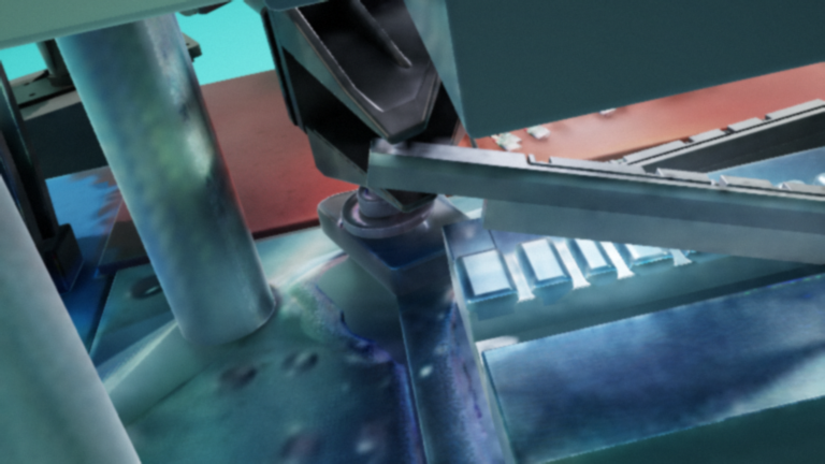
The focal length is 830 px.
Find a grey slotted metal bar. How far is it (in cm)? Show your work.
Position in the image: (686, 223)
Endpoints: (593, 240), (602, 162)
Apparent size = √((602 − 593)² + (240 − 162)²) = 79 px
Real size ≈ 2.5 cm
Distance = focal length × real size / apparent size = 830 × 2.5 / 79 = 26.3 cm
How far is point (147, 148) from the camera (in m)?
0.315
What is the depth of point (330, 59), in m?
0.266
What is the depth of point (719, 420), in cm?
21.5
